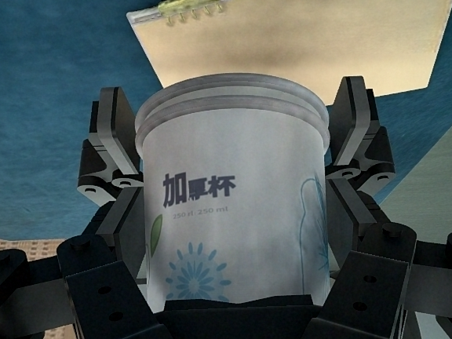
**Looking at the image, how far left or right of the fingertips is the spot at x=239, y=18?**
Right 0.5cm.

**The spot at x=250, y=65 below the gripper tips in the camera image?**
No.

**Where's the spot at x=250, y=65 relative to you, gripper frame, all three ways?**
Right 1.4cm / up 2.8cm / forward 19.3cm.

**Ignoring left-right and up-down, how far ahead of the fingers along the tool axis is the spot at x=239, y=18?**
Approx. 15.7cm.

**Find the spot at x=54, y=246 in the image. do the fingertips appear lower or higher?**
Higher.

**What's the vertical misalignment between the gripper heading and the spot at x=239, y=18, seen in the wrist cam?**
Up 6.3cm.

